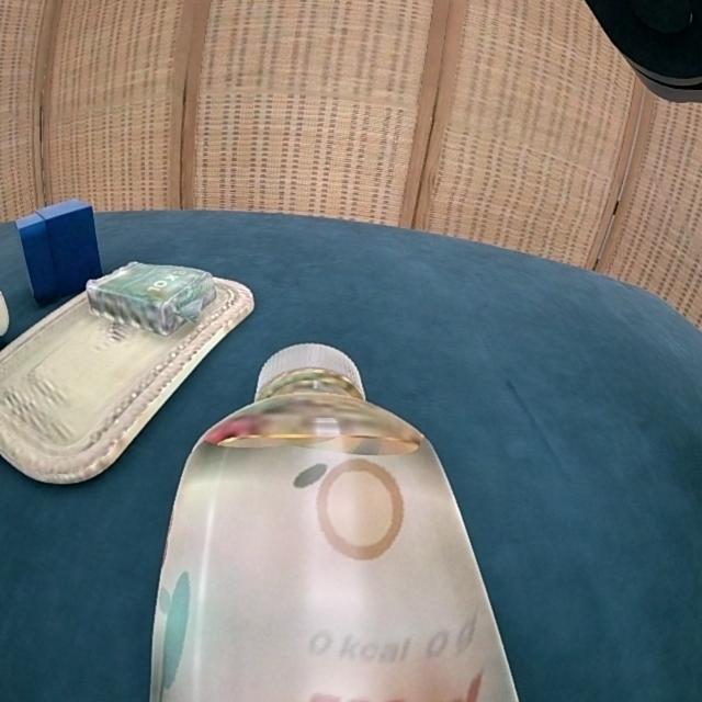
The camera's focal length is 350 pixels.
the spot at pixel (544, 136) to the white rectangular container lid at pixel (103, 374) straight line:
82.7 cm
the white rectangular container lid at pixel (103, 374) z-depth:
14.5 cm
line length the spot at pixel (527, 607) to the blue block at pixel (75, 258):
32.4 cm
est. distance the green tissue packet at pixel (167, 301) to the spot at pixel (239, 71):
61.1 cm
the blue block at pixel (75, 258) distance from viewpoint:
19.8 cm
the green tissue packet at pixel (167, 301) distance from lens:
17.2 cm
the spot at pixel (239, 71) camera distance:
49.9 cm
